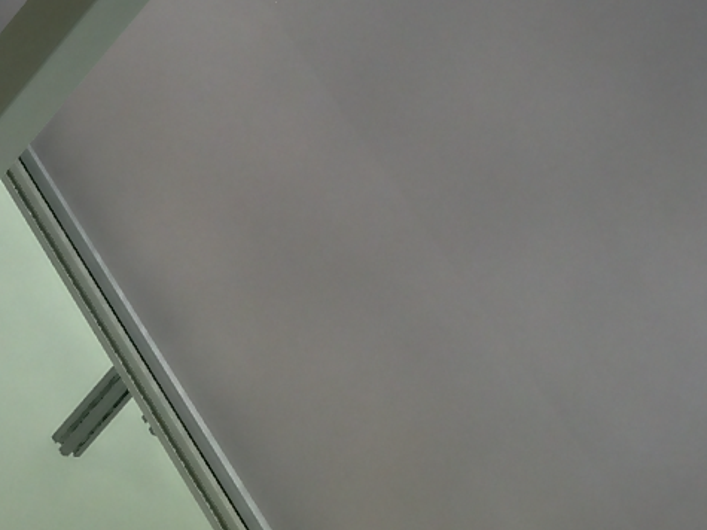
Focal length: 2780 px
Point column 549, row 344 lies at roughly 9 ft from the camera.
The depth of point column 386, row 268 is 10 ft.
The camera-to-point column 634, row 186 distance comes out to 9 ft.
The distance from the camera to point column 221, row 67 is 10 ft.
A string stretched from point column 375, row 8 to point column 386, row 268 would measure 1 ft.
